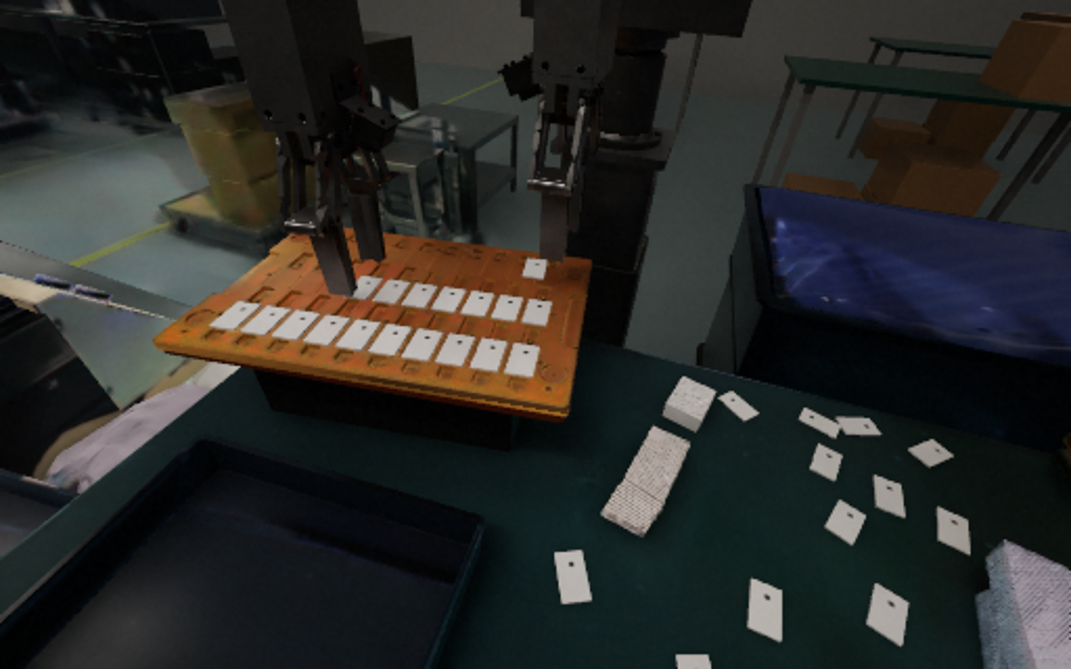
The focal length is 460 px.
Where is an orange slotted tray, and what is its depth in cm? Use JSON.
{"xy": [553, 383], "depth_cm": 33.4}
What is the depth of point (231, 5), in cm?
25.4
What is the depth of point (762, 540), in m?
0.359
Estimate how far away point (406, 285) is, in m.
0.423
